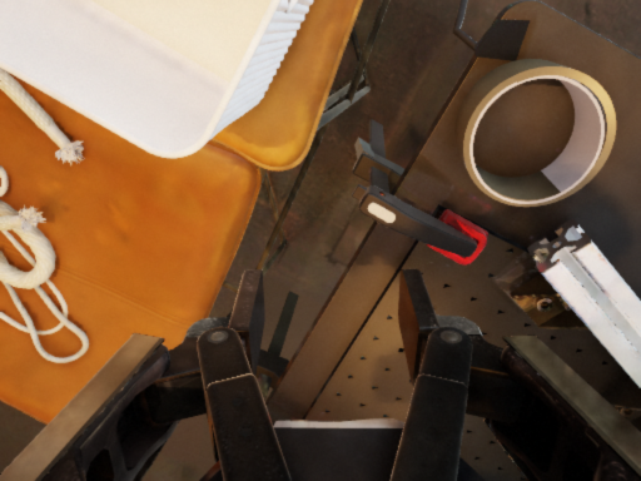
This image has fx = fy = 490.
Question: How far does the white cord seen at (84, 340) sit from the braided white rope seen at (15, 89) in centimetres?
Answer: Roughly 29.0 cm

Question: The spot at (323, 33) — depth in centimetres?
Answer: Roughly 38.6 cm

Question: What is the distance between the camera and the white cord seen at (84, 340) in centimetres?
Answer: Roughly 57.0 cm

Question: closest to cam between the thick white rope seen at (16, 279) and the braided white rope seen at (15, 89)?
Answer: The braided white rope

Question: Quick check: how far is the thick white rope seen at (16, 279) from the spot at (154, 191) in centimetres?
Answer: Roughly 21.2 cm

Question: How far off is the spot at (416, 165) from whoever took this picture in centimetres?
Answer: Roughly 37.0 cm

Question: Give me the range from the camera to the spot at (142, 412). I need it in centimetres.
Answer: Roughly 13.0 cm

